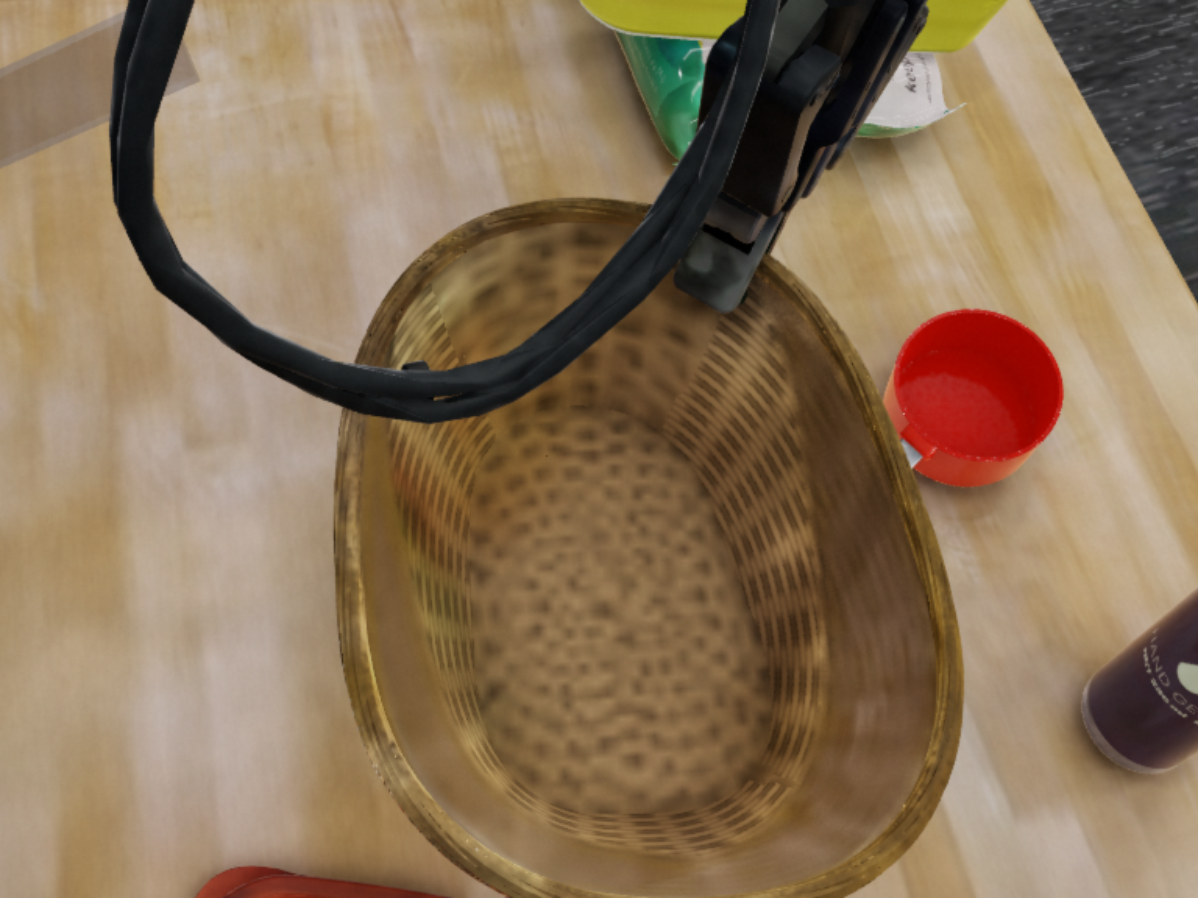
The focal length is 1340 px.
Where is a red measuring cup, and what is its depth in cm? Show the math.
Location: (952, 413)
Opposite edges: (932, 478), (1012, 318)
Apparent size = sqrt((1012 - 932)**2 + (478 - 318)**2) = 179 px
True size ~ 7.9 cm
Distance from the camera = focal length * true size / apparent size = 1340 * 7.9 / 179 = 59.1 cm
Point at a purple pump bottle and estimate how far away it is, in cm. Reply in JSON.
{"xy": [1189, 657], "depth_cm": 47.7}
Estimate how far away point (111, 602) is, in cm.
50.2
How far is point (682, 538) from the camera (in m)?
0.434
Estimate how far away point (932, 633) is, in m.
0.376
